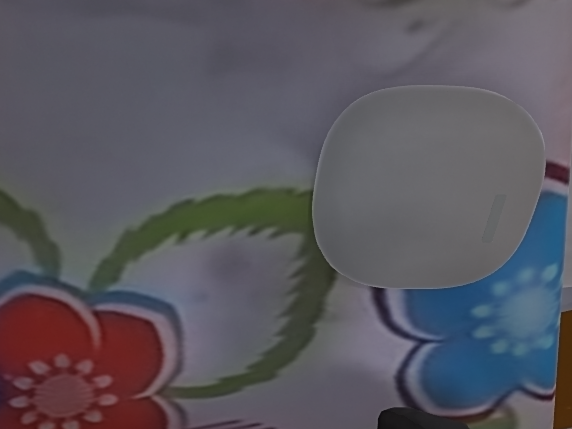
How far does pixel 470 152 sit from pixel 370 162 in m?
0.020

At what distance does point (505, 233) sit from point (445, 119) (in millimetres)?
31

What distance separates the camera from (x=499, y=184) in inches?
5.98

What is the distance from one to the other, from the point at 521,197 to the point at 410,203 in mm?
24

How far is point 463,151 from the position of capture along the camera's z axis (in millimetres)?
146

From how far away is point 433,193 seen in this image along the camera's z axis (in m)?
0.150

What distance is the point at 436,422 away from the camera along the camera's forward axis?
0.361ft

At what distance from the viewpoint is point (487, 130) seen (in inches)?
5.76

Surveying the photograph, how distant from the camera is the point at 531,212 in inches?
6.31

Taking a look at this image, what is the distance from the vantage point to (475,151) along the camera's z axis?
0.482 ft

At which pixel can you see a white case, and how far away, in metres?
(419,169), 0.147 metres

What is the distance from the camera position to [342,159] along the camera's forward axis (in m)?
0.148

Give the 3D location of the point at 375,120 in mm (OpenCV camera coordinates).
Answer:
(17, -19, 145)

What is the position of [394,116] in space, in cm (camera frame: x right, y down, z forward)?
(2.1, -1.9, 14.4)
